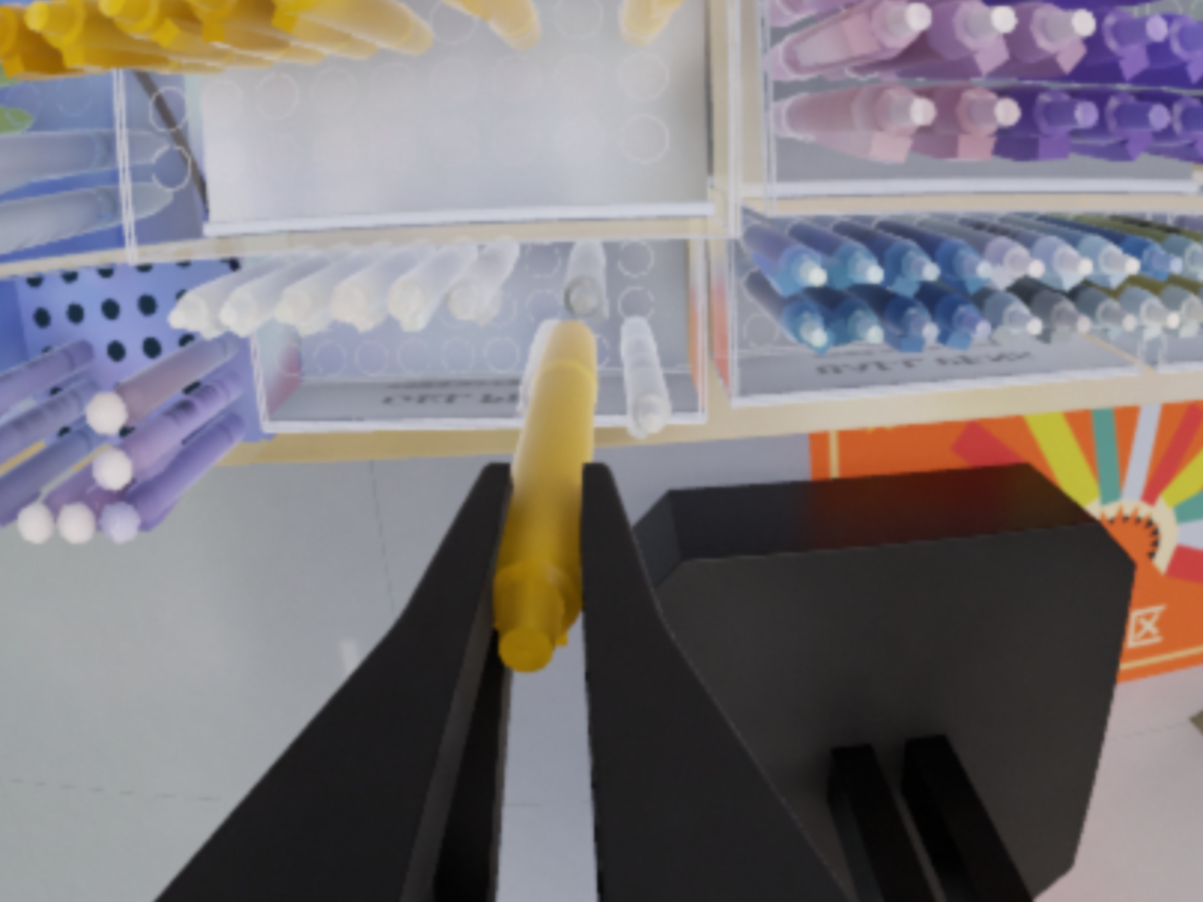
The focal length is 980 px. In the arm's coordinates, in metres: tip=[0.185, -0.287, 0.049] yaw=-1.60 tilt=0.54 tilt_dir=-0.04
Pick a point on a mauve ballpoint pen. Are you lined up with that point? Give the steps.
Mauve ballpoint pen: pixel (879, 120)
Where the gripper would land: (573, 308)
Error right in the image: about 0.058 m
Error up in the image: about 0.050 m
Image right, in the arm's axes = (cos(yaw), sin(yaw)) = (cos(-1.60), sin(-1.60)) = (-0.029, -1.000)
Image up, in the arm's axes = (-sin(yaw), cos(yaw)) = (1.000, -0.029)
Move = error right * image right + error up * image up = 0.058 * (-0.029, -1.000) + 0.050 * (1.000, -0.029) = (0.048, -0.059) m
Target = tip + move = (0.185, -0.287) + (0.048, -0.059) = (0.233, -0.346) m
Length of the move = sqrt(0.048^2 + (-0.059)^2) = 0.076 m
Lined up (within 0.02 m)? 0.076 >= 0.02, so no
